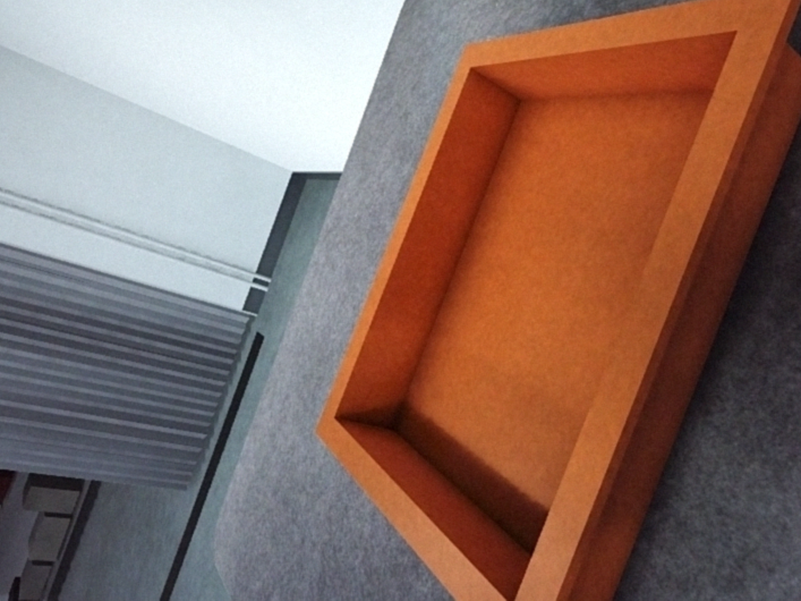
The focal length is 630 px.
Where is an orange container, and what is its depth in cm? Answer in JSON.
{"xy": [517, 303], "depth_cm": 46.4}
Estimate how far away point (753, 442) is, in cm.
30.4
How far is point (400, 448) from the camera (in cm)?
49.7
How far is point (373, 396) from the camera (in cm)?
52.4
